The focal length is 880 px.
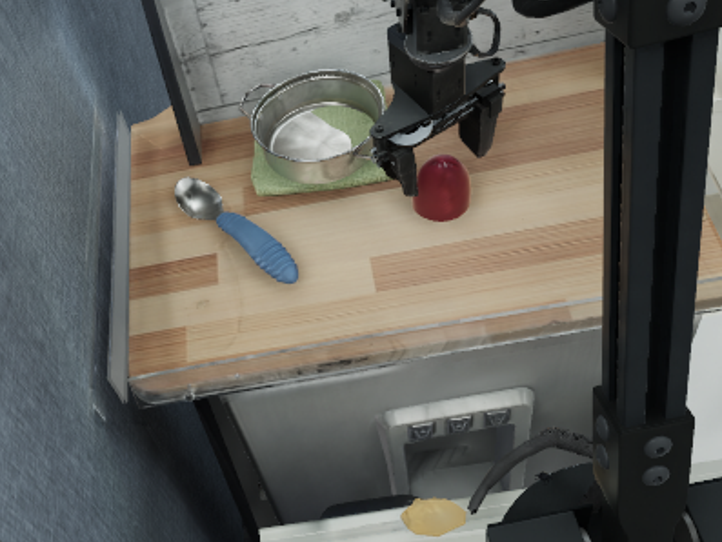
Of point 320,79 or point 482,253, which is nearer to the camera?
point 482,253

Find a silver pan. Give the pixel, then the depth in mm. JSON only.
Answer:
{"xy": [275, 115], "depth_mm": 696}

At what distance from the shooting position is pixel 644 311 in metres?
0.268

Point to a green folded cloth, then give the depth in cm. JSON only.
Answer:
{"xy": [279, 186], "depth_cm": 66.1}

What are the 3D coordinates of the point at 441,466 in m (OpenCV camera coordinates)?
(0.074, 0.185, 0.828)

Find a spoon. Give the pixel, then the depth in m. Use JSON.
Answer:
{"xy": [193, 199], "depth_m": 0.670}

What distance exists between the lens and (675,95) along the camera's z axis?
0.781ft

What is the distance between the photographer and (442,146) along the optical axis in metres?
0.680

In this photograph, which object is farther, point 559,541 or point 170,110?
point 170,110

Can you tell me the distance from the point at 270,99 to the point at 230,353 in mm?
215

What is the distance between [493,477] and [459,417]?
0.319 m

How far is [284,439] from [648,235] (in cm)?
48.0

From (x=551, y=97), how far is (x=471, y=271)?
0.577 ft

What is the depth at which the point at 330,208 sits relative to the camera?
654 millimetres

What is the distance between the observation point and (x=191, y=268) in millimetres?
632

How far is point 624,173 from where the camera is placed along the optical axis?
247 mm

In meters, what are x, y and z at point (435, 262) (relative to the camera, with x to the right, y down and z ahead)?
(0.050, -0.005, 0.613)

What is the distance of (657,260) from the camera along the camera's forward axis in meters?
0.267

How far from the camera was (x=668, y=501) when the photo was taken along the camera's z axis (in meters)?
0.314

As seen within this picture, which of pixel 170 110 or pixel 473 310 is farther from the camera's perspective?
pixel 170 110
